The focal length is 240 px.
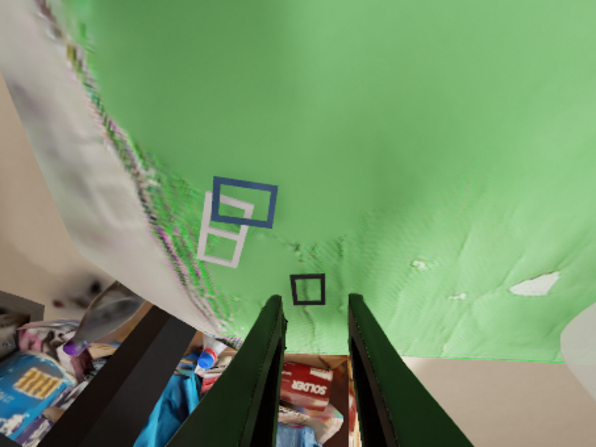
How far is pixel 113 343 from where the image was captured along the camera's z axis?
22.22 inches

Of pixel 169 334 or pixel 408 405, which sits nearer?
pixel 408 405

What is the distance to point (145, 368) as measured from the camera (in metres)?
0.244

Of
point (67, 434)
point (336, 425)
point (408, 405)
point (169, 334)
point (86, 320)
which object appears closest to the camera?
point (408, 405)

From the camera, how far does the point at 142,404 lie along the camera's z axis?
9.24 inches

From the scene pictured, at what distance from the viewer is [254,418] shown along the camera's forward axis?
5.7 centimetres

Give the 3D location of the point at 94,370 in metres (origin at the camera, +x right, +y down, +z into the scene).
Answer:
(-0.445, 0.318, 0.572)

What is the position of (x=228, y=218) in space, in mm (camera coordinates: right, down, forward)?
(-21, -2, 77)

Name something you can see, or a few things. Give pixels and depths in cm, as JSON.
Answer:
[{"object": "red cardboard box", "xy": [296, 388], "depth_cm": 49.5}]

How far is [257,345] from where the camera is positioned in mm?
70

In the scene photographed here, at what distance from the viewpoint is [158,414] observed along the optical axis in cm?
57.6

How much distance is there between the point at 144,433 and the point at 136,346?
45.2 cm

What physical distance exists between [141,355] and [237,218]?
0.247m

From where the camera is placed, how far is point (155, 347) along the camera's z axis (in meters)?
0.260

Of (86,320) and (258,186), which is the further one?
(86,320)

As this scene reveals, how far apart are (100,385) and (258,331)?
24.9cm

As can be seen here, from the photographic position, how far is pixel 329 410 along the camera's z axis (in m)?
0.521

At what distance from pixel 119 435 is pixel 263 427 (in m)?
0.218
